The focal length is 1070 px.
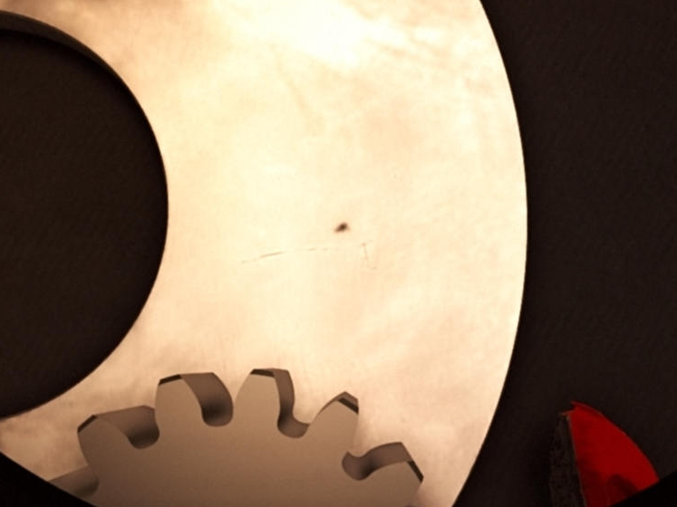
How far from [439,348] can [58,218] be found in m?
0.051

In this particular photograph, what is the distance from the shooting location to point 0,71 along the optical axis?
0.140 metres

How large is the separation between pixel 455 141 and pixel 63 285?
5.3 centimetres

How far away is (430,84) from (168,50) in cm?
3.2

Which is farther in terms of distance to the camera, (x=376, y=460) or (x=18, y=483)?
(x=376, y=460)

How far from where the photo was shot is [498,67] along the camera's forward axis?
5.13 inches

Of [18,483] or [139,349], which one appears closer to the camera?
[18,483]

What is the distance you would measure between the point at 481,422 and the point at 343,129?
3.9 cm

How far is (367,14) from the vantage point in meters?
0.131

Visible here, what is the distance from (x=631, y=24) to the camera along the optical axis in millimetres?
139

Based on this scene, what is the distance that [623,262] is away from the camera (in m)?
0.136

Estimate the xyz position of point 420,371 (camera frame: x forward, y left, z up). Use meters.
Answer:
(0.127, -0.010, -0.014)

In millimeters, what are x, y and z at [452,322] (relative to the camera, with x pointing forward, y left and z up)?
(127, -14, -8)

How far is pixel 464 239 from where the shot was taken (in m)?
0.128

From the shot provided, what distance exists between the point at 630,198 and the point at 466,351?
0.031 m

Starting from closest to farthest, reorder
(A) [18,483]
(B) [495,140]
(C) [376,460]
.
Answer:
(A) [18,483]
(C) [376,460]
(B) [495,140]

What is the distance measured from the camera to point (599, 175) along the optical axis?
0.450ft

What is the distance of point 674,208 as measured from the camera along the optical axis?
0.137 metres

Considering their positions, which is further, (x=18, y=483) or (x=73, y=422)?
(x=73, y=422)

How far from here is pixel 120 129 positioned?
0.455 feet

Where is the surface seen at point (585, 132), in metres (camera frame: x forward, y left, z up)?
(0.138, -0.032, 0.016)

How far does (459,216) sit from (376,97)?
1.8 cm

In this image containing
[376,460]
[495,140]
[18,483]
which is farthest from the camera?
[495,140]
